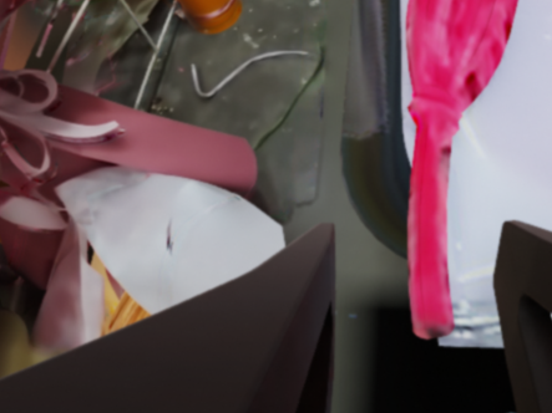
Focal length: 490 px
The scene depth at the pink pipe cleaner petal @ (454, 9) is 12.4cm.
Between the point at (418, 129) and the point at (523, 245), the lens is nearest to the point at (523, 245).
Of the point at (547, 157) and the point at (95, 184), the one nearer the lens is the point at (547, 157).
The depth of the point at (521, 348) is 6.8cm.
Of the point at (410, 260) and the point at (87, 218), the one with the larger depth is the point at (87, 218).
